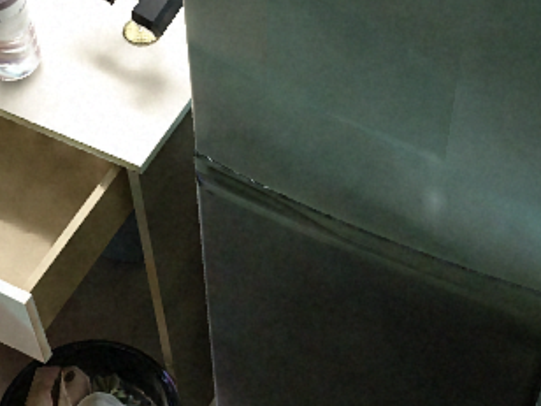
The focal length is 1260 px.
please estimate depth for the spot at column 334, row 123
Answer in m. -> around 1.34 m
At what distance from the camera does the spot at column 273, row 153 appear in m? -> around 1.43 m
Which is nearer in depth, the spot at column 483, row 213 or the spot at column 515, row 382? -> the spot at column 483, row 213
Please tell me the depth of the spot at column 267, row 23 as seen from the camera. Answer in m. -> around 1.28 m
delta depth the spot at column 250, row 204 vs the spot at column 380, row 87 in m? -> around 0.27 m
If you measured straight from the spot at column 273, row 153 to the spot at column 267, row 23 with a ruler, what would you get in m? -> around 0.20 m
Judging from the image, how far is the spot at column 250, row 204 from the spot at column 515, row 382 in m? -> around 0.38 m
